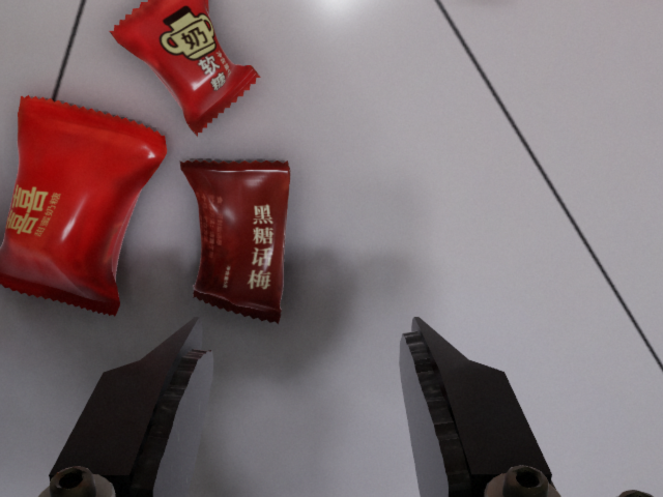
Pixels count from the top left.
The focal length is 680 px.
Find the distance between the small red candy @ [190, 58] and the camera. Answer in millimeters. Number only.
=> 188
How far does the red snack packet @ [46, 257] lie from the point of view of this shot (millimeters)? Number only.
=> 198
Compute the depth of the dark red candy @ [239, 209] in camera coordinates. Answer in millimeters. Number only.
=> 208
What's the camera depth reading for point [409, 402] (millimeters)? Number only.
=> 134
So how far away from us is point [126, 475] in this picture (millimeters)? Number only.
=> 93
